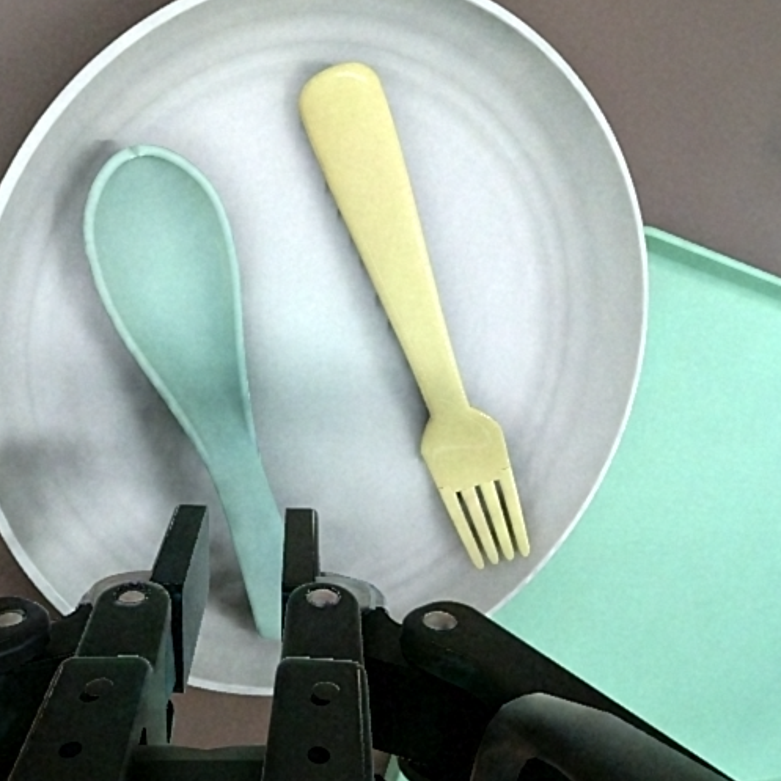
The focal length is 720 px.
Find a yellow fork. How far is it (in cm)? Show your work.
Pixel: (392, 230)
Endpoints: (329, 67), (475, 485)
Apparent size = √((475 - 329)² + (485 - 67)²) = 443 px
Real size ≈ 13.4 cm
Distance from the camera = focal length × real size / apparent size = 720 × 13.4 / 443 = 21.8 cm
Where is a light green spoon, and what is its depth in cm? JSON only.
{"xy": [194, 293], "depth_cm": 19.4}
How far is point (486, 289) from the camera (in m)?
0.229
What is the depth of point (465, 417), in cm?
22.3
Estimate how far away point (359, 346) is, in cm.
21.8
